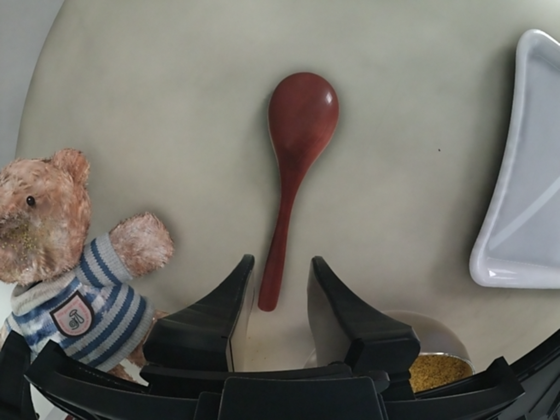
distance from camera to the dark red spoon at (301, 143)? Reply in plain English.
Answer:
Maybe 13.2 cm.
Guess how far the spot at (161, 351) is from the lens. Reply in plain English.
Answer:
That's 5.0 cm.
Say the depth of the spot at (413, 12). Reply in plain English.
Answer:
About 10.2 cm.
